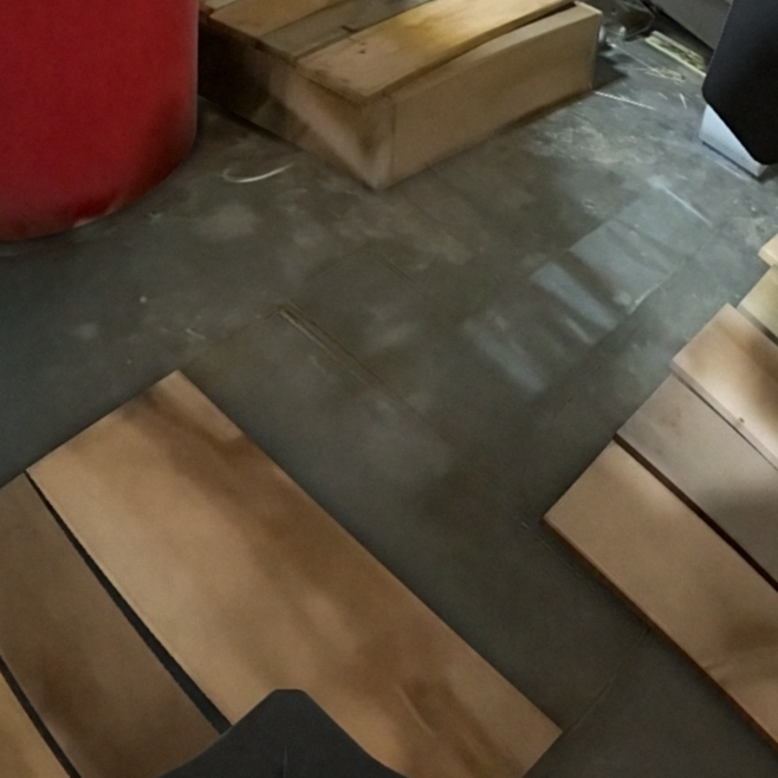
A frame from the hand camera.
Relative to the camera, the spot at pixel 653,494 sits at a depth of 25.9 centimeters.
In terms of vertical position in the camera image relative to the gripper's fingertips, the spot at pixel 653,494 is further up.
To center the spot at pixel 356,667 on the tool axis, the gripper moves 2.2 centimeters right and 6.8 centimeters down.
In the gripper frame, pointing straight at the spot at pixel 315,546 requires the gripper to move down.
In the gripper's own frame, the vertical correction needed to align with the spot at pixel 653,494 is 1.9 centimeters down.
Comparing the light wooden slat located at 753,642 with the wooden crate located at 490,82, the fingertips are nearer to the light wooden slat.
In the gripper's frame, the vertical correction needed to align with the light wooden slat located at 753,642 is 7.1 centimeters down.
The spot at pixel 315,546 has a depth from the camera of 25.1 centimeters.
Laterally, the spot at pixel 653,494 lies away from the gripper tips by 15.4 centimeters right.
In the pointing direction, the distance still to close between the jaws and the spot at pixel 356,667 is 13.4 centimeters.
